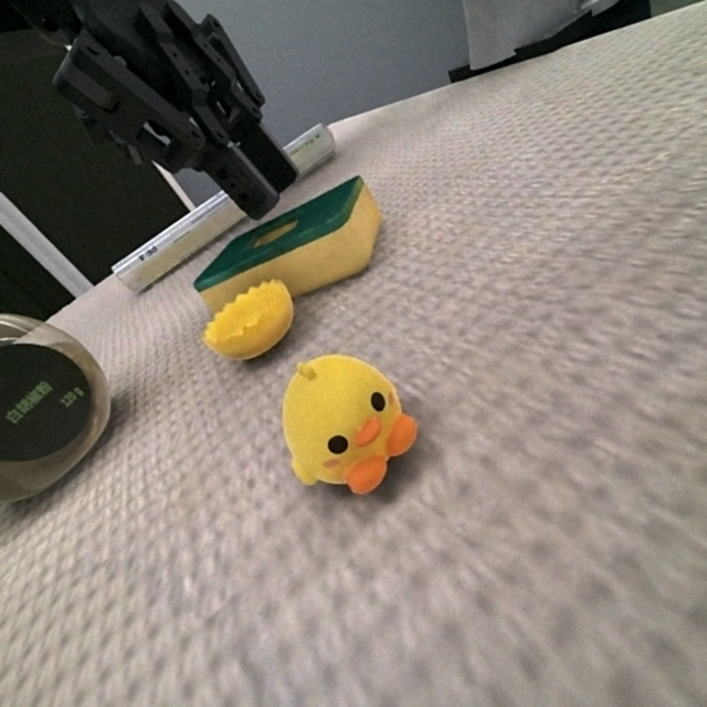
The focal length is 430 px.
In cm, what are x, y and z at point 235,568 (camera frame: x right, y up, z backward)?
(-3.3, -6.0, -12.1)

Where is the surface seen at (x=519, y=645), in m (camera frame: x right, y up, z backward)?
(0.029, -0.052, -0.076)

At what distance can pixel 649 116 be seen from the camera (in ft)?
0.663

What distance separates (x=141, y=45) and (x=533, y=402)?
9.27 inches

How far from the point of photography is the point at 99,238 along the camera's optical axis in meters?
1.334

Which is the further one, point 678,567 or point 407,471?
point 407,471

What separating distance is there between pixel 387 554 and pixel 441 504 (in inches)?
0.68

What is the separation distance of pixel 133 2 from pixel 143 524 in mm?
244

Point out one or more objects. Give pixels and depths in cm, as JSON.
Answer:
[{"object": "small yellow cup", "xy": [271, 316], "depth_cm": 19.6}, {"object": "yellow toy duck", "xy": [322, 431], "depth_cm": 10.6}]

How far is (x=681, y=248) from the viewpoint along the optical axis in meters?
0.128

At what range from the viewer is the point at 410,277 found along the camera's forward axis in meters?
0.200

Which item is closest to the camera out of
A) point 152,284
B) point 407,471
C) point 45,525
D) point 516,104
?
point 407,471

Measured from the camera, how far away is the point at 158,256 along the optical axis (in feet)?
1.622

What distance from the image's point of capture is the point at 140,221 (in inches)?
56.48

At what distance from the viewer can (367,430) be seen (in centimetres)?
10.6

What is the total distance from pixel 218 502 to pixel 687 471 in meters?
0.131

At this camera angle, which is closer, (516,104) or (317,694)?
(317,694)

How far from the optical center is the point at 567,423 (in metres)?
0.103
